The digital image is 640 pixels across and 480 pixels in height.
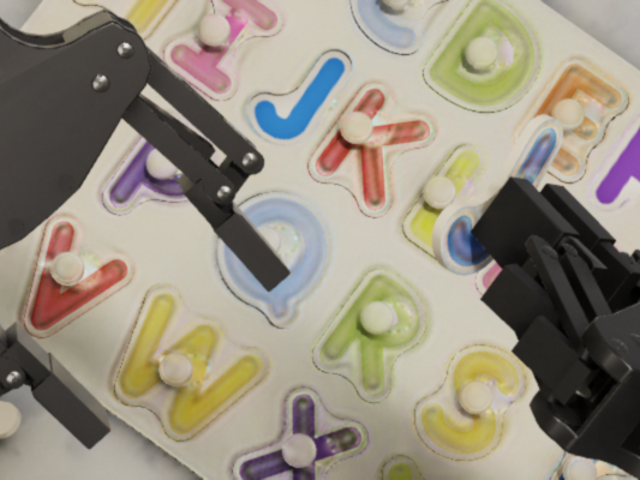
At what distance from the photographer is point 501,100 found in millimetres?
765

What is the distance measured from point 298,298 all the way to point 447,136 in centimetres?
8.6

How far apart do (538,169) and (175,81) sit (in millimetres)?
93

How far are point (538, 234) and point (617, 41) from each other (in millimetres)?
331

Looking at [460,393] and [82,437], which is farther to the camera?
[460,393]

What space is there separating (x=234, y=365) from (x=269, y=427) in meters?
0.03

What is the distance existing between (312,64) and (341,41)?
0.01m

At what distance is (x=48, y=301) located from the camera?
0.74 meters

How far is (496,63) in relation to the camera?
0.77 meters

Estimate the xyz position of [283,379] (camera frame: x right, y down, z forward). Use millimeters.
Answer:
(-13, 52, 737)

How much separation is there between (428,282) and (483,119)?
68 mm

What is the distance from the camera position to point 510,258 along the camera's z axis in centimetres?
47.0

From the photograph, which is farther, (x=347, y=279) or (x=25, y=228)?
(x=347, y=279)

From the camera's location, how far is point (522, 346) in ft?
1.39

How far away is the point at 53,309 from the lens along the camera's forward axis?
73.6 cm

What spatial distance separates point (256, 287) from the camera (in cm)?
74.3

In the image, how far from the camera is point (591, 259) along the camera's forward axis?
45.8cm

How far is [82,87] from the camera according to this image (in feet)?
1.53

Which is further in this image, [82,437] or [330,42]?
[330,42]

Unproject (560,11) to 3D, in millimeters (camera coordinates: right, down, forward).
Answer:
(95, -91, 781)

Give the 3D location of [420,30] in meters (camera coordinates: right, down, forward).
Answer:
(0.039, -0.082, 0.768)
